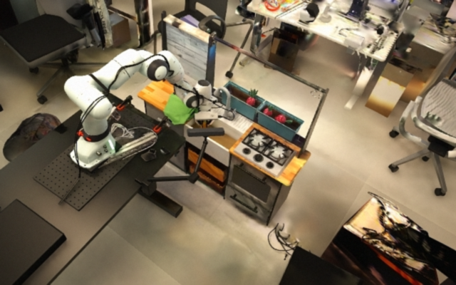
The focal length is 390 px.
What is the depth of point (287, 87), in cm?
344.6
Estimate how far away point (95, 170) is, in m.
1.91
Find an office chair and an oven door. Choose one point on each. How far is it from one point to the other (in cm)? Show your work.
Office chair: at (63, 26), depth ~ 285.1 cm
Oven door: at (254, 183), depth ~ 235.1 cm
Offset in the image plane ~ 176.7 cm
Depth offset = 285.1 - 235.1 = 50.0 cm
Straight-line distance = sqrt(offset in the image plane**2 + depth offset**2) = sqrt(176.7**2 + 50.0**2) = 183.6 cm
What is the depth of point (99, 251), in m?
2.39
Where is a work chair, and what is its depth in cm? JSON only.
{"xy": [442, 108], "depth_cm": 252.9}
